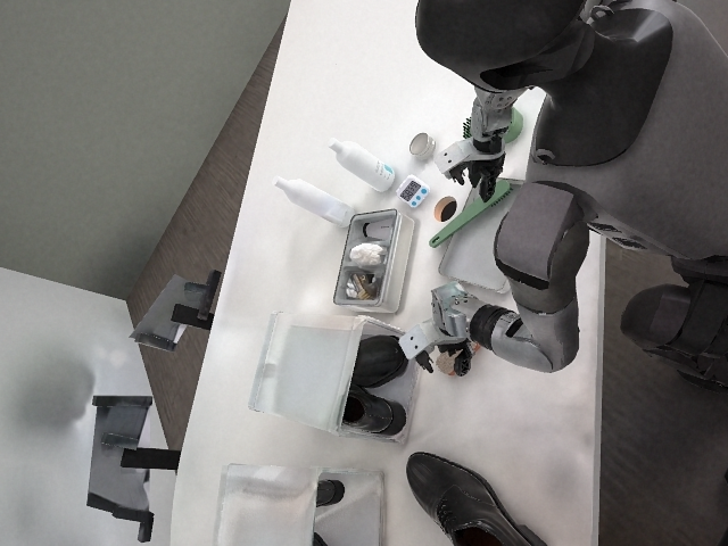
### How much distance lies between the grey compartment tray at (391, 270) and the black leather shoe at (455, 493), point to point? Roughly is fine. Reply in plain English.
A string stretched from the grey compartment tray at (391, 270) to the black leather shoe at (455, 493) would measure 46 cm.

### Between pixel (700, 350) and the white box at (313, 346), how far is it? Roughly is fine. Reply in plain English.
distance from the white box at (313, 346) to pixel (700, 350) is roughly 63 cm

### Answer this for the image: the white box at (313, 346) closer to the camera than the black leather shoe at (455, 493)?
nope

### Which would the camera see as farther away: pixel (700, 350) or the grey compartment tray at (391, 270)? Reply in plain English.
For pixel (700, 350) versus the grey compartment tray at (391, 270), the deeper object is the grey compartment tray at (391, 270).

